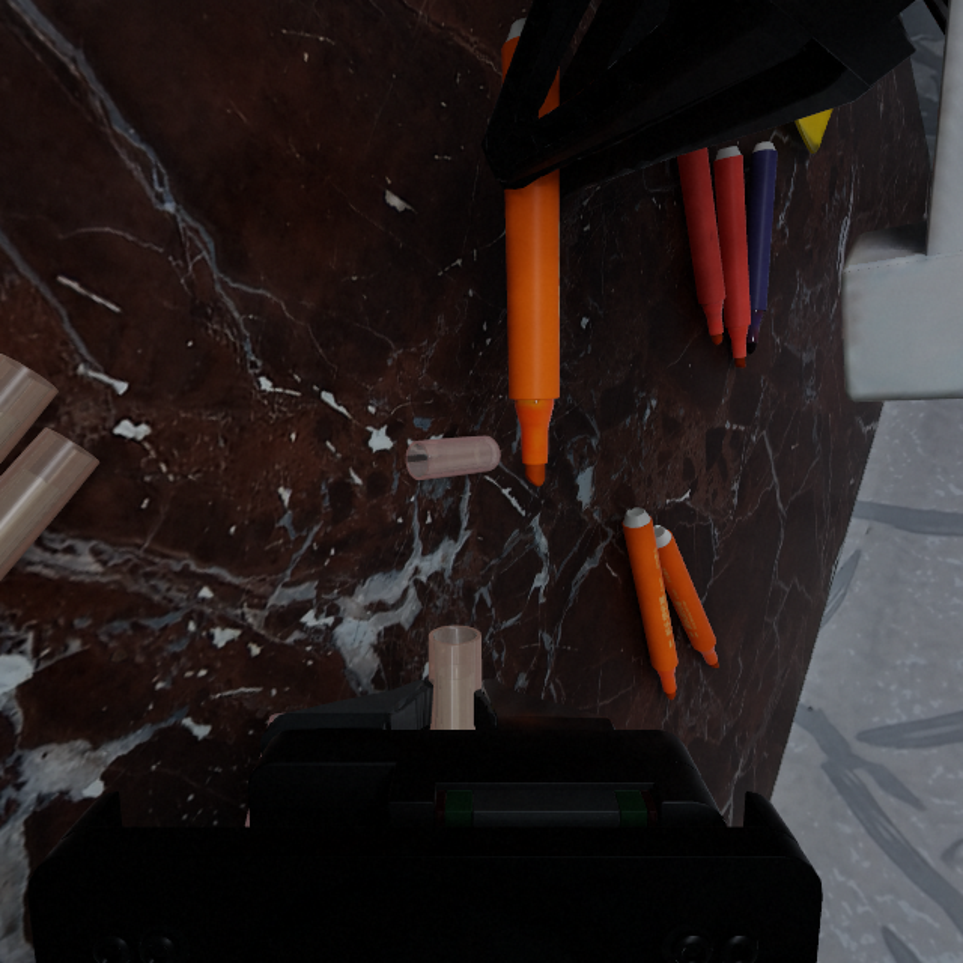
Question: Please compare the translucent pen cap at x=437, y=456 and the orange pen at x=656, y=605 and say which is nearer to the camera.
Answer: the translucent pen cap

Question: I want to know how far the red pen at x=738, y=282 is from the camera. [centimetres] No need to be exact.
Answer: The depth is 39 cm.

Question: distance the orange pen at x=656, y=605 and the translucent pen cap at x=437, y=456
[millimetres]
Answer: 177 mm

